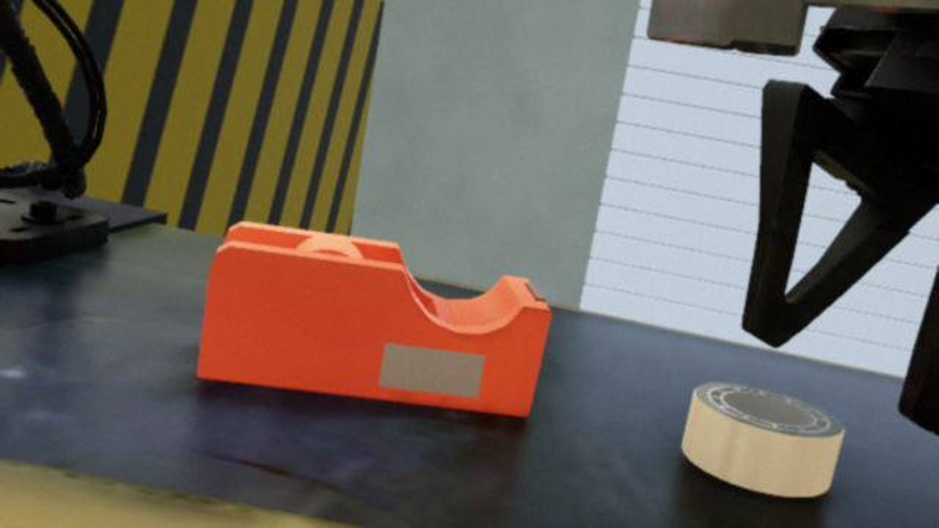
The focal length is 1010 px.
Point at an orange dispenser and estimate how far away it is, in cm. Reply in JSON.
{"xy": [376, 355], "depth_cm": 28.6}
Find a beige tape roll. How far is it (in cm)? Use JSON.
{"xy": [724, 437], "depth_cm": 27.2}
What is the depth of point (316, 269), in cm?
27.8
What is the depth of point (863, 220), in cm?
33.1
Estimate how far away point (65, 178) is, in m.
0.40
